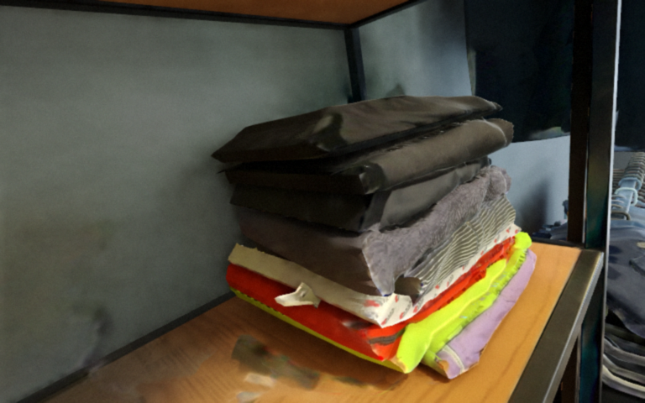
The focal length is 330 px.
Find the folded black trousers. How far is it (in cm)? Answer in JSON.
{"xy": [406, 120], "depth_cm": 26.8}
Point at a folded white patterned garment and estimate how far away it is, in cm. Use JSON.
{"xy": [365, 309], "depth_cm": 24.1}
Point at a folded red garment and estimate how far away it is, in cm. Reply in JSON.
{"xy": [364, 341], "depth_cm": 23.7}
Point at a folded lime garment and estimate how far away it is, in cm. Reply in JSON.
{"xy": [423, 334], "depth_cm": 25.6}
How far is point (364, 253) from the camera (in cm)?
20.2
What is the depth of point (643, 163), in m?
1.183
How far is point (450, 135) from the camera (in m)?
0.284
